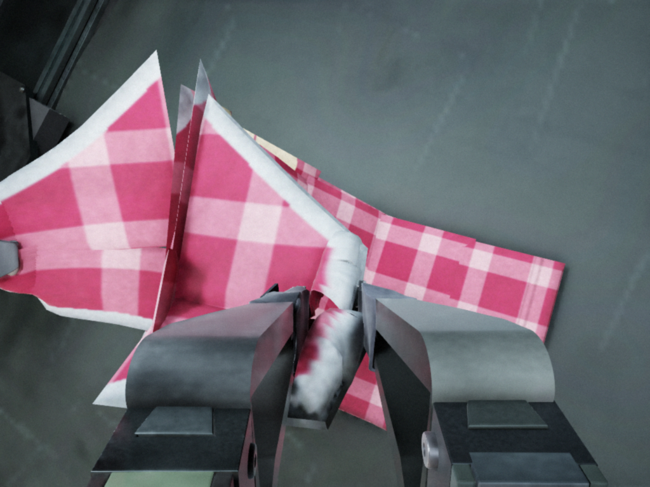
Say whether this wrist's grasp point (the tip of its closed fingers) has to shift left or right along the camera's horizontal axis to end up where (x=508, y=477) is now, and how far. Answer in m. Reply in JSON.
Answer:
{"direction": "right", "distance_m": 0.021}

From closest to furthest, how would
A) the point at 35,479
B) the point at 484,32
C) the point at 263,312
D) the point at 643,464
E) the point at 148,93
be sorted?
the point at 263,312, the point at 148,93, the point at 643,464, the point at 484,32, the point at 35,479

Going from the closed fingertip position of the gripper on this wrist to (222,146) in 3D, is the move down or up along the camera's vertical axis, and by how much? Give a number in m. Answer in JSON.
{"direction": "up", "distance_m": 0.054}

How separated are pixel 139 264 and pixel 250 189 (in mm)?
80

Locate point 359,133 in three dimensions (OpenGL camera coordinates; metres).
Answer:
(0.030, 0.094, -0.389)

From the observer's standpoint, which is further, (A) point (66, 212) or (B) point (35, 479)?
(B) point (35, 479)

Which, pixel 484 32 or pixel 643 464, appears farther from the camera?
pixel 484 32

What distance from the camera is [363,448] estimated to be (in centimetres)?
34.5

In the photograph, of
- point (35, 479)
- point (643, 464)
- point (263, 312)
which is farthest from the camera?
point (35, 479)

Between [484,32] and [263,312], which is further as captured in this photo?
[484,32]

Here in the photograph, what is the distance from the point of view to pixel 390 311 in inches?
4.05

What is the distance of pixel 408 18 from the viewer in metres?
0.391

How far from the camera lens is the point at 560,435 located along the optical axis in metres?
0.064

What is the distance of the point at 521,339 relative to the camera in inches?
2.92

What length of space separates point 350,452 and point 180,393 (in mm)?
310

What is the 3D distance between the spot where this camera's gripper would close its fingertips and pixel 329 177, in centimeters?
25.0

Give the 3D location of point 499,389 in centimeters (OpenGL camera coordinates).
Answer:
(2.7, -2.3, -7.1)

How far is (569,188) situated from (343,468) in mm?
269

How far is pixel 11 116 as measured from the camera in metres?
0.473

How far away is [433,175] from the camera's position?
1.188 feet

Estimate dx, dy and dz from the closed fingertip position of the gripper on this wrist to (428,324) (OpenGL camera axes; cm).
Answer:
(1.6, 0.2, 6.8)

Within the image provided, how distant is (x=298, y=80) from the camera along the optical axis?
41.7 cm

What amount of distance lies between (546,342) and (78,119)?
0.508 metres

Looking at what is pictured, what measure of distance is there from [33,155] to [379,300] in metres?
0.469

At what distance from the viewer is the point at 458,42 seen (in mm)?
373

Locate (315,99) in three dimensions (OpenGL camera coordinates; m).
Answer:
(-0.008, 0.129, -0.408)

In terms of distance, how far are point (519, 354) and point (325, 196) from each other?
0.856 feet
